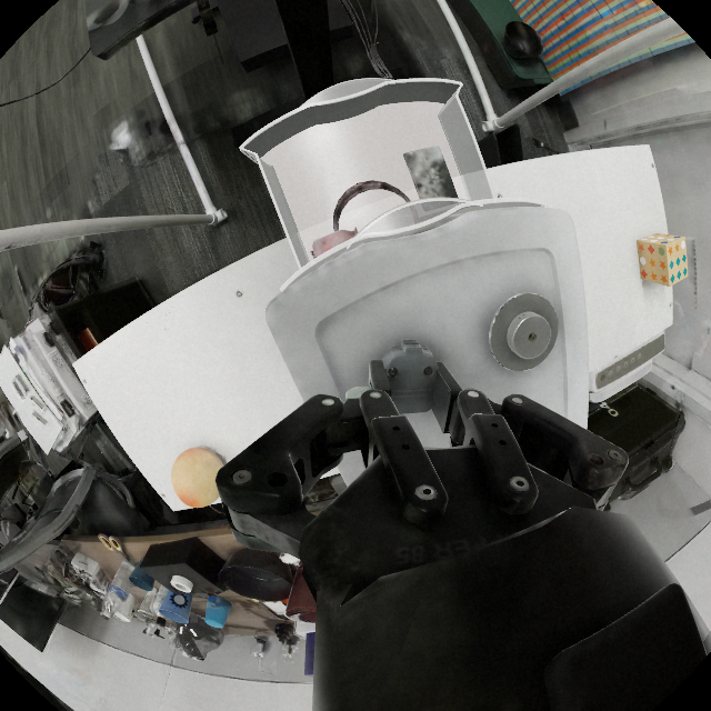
Question: Which would the camera see as farther away: the grey serial plug at x=409, y=380 or the black bowl at x=526, y=37? Reply in plain English.
Answer: Between the black bowl at x=526, y=37 and the grey serial plug at x=409, y=380, the one that lies farther from the camera is the black bowl.

Question: From where this photo was taken, how far away is the black box at x=181, y=552? [centimetres] A rough figure will do. Reply in plain English.
Answer: From the lens, the black box at x=181, y=552 is about 54 cm away.

Question: closest to cam between pixel x=61, y=364 and the metal pulley at x=528, y=318? Reply in plain English.
Answer: Comparing pixel x=61, y=364 with the metal pulley at x=528, y=318, the nearer to the camera is the metal pulley at x=528, y=318.

Question: Compute the depth of pixel x=446, y=279 in camera coordinates. [centimetres] A rough figure will do. Reply in plain English.
Answer: From where the picture was taken, pixel x=446, y=279 is about 15 cm away.

Question: Which of pixel x=606, y=349 and the flat white packaging at x=51, y=387 is the camera farther from? Reply in plain English.
Answer: Between pixel x=606, y=349 and the flat white packaging at x=51, y=387, the one lying at greater depth is the flat white packaging at x=51, y=387.

Question: How far does pixel x=700, y=364 lie from the point of view of this shot? [centimetres] A rough figure will do. Reply in plain English.
Answer: Along the camera's viewing axis, pixel x=700, y=364 is 69 cm out.

Question: What's the camera depth reading for pixel x=224, y=88? [centimetres] A rough figure will do. Reply in plain English.
Answer: The estimated depth of pixel x=224, y=88 from the camera is 81 cm.

